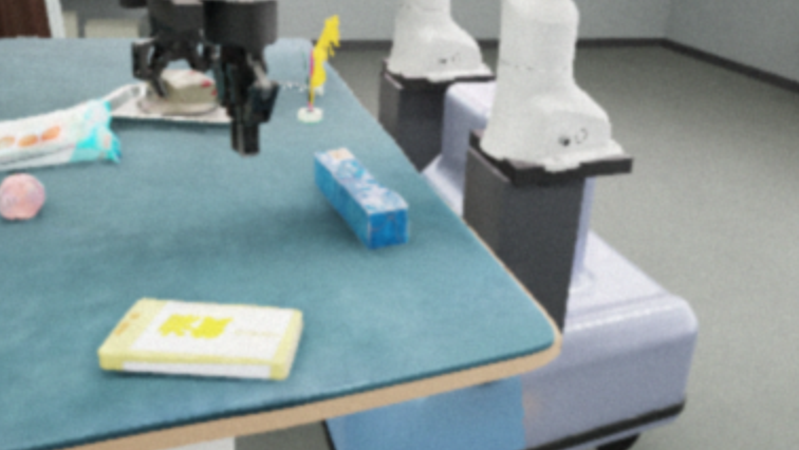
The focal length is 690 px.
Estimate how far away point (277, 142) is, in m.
1.06
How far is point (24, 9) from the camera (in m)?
1.88
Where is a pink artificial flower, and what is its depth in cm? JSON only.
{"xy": [24, 199], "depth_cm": 77.0}
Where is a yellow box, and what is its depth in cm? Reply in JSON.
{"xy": [161, 334], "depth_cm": 56.7}
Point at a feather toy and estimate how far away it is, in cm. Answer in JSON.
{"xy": [309, 117], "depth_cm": 114.9}
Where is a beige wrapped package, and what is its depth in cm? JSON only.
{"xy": [191, 94], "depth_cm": 108.8}
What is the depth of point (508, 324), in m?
0.66
